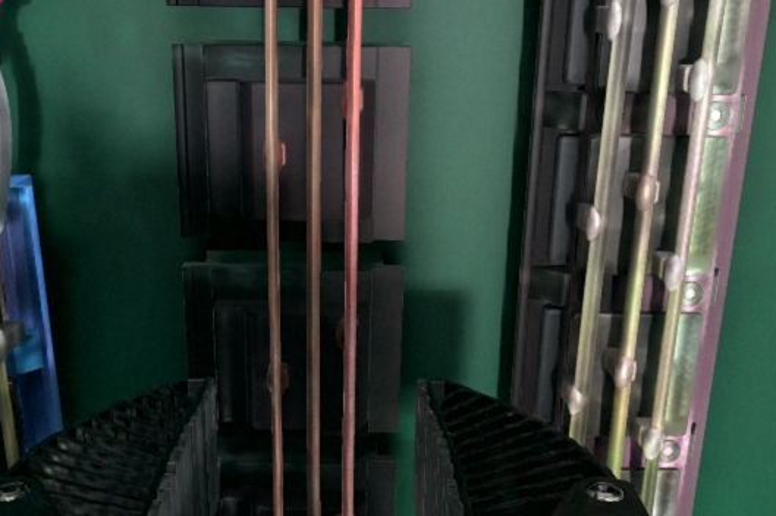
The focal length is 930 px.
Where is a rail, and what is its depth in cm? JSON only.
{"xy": [279, 122], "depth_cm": 20.6}
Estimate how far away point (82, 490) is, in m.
0.136
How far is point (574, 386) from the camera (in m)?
0.217
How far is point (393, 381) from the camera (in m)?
0.241
